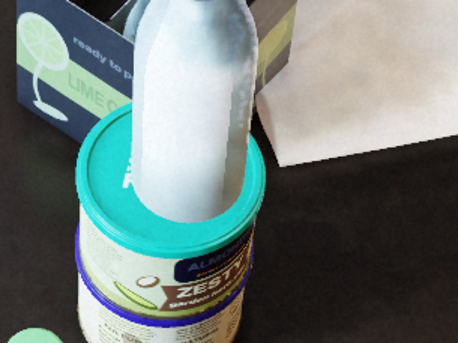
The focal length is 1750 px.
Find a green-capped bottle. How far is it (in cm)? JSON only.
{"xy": [177, 41], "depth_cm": 65.9}
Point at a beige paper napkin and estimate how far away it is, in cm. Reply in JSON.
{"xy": [401, 27], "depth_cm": 102.1}
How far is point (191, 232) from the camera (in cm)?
78.5
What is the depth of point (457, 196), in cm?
95.7
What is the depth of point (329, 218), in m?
0.943
